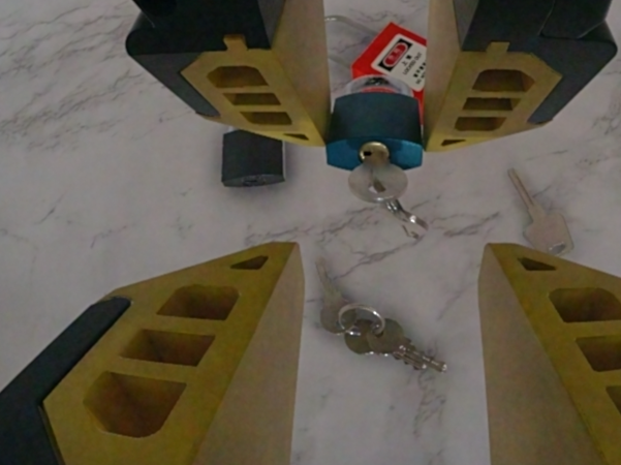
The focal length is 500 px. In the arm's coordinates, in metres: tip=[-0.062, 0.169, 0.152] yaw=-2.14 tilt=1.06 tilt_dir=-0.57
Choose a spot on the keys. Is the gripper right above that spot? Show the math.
Keys: pixel (391, 187)
Going straight down, the gripper lands at: (390, 329)
Gap right in the image ≈ -0.001 m
Gap up in the image ≈ 0.017 m
Image right, in the arm's axes = (cos(yaw), sin(yaw)) = (cos(-2.14), sin(-2.14)) = (-0.539, -0.842)
Image up, in the arm's axes = (-sin(yaw), cos(yaw)) = (0.842, -0.539)
Move = gap right · image right + gap up · image up = -0.001 · (-0.539, -0.842) + 0.017 · (0.842, -0.539) = (0.015, -0.008) m
Goal = tip + move = (-0.062, 0.169) + (0.015, -0.008) = (-0.047, 0.161) m
Length of the move = √(0.015² + (-0.008)²) = 0.017 m
Lined up (within 0.02 m)? 0.017 < 0.02, so yes
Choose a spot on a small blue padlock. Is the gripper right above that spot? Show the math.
Small blue padlock: pixel (362, 113)
Going straight down, the gripper lands at: (390, 329)
Gap right in the image ≈ -0.008 m
Gap up in the image ≈ 0.042 m
Image right, in the arm's axes = (cos(yaw), sin(yaw)) = (cos(-2.14), sin(-2.14)) = (-0.539, -0.842)
Image up, in the arm's axes = (-sin(yaw), cos(yaw)) = (0.842, -0.539)
Move = gap right · image right + gap up · image up = -0.008 · (-0.539, -0.842) + 0.042 · (0.842, -0.539) = (0.040, -0.016) m
Goal = tip + move = (-0.062, 0.169) + (0.040, -0.016) = (-0.022, 0.153) m
Length of the move = √(0.040² + (-0.016)²) = 0.043 m
Lined up (within 0.02 m)? 0.043 ≥ 0.02, so no
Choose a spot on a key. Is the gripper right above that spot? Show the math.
Key: pixel (540, 235)
Going straight down, the gripper lands at: (390, 329)
Gap right in the image ≈ 0.074 m
Gap up in the image ≈ 0.045 m
Image right, in the arm's axes = (cos(yaw), sin(yaw)) = (cos(-2.14), sin(-2.14)) = (-0.539, -0.842)
Image up, in the arm's axes = (-sin(yaw), cos(yaw)) = (0.842, -0.539)
Move = gap right · image right + gap up · image up = 0.074 · (-0.539, -0.842) + 0.045 · (0.842, -0.539) = (-0.002, -0.087) m
Goal = tip + move = (-0.062, 0.169) + (-0.002, -0.087) = (-0.064, 0.082) m
Length of the move = √((-0.002)² + (-0.087)²) = 0.087 m
Lined up (within 0.02 m)? 0.087 ≥ 0.02, so no
